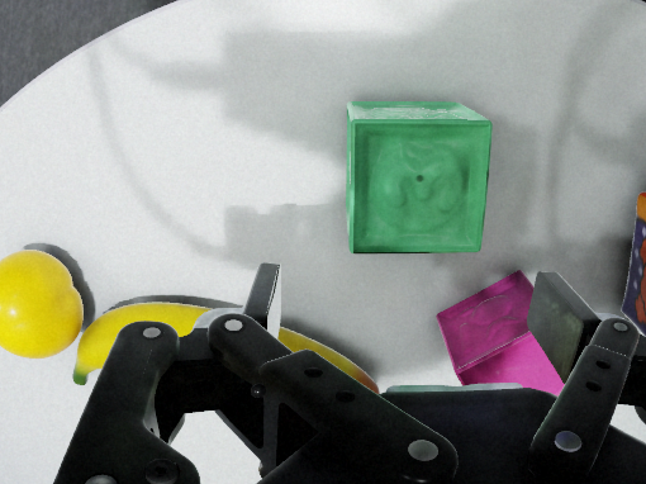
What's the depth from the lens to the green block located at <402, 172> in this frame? Its depth is about 186 millimetres.
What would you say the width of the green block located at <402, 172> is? I'd put it at 58 millimetres.
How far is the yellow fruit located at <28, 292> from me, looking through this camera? Estimated at 225 millimetres.
